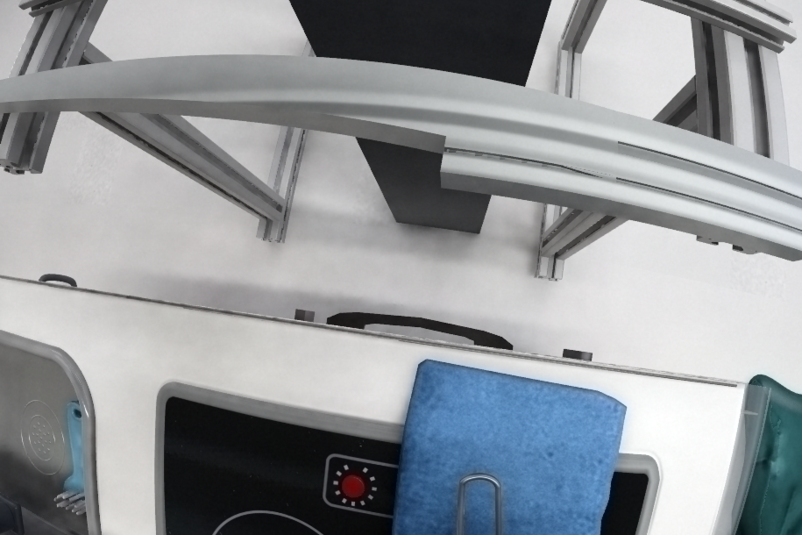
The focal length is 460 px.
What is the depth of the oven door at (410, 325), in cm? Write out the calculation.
Real size: about 15.3 cm
Endpoints: (334, 315), (505, 339)
Size in pixels = sqrt((505 - 334)^2 + (339 - 315)^2) = 173 px
Depth = focal length * real size / size in pixels = 460 * 15.3 / 173 = 40.7 cm
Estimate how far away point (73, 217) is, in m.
0.756
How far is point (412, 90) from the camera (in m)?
0.166
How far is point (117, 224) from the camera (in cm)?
75.6
